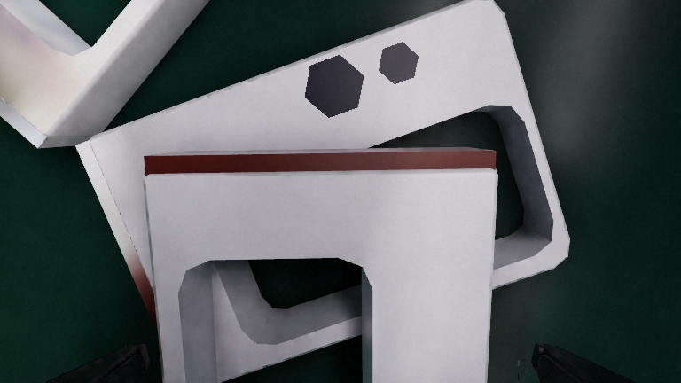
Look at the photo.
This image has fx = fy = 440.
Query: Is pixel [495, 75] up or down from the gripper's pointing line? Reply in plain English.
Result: The gripper should go up.
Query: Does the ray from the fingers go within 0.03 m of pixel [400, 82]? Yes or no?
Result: No
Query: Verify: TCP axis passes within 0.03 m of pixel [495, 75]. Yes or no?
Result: No
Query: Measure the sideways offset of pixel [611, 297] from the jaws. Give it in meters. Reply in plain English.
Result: 0.076 m to the right, approximately.
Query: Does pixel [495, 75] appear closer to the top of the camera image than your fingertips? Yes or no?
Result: Yes.
